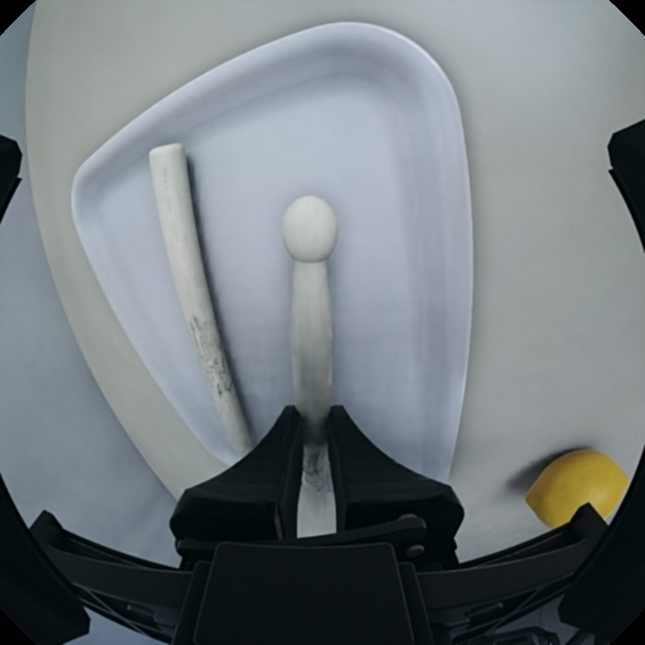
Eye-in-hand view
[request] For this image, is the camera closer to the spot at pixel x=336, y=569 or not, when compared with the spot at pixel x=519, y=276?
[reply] yes
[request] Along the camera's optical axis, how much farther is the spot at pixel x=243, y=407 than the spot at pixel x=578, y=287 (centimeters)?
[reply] ~10.2cm
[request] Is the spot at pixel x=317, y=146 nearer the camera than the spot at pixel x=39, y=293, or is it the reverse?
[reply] the spot at pixel x=317, y=146
